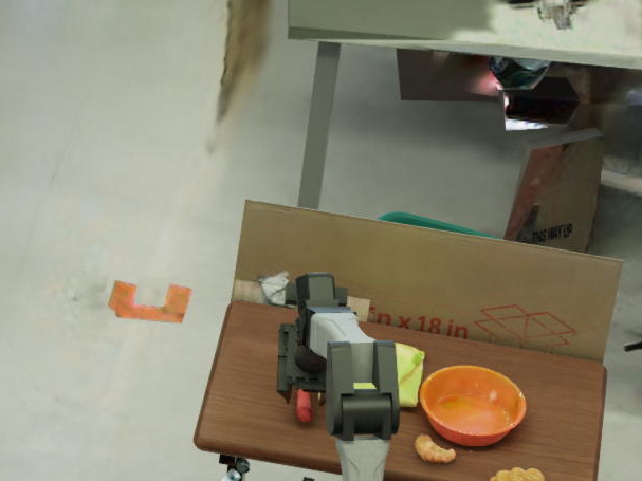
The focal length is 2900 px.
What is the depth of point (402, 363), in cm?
446.3
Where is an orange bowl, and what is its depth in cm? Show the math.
Location: (476, 414)
Edges: (422, 405), (525, 405)
Span in the image = 525 - 422 = 103 px
Real span ≈ 15.9 cm
Depth = focal length · real span / span in the image = 2900 · 15.9 / 103 = 447.7 cm
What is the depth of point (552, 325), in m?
4.54
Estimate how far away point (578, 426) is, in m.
4.42
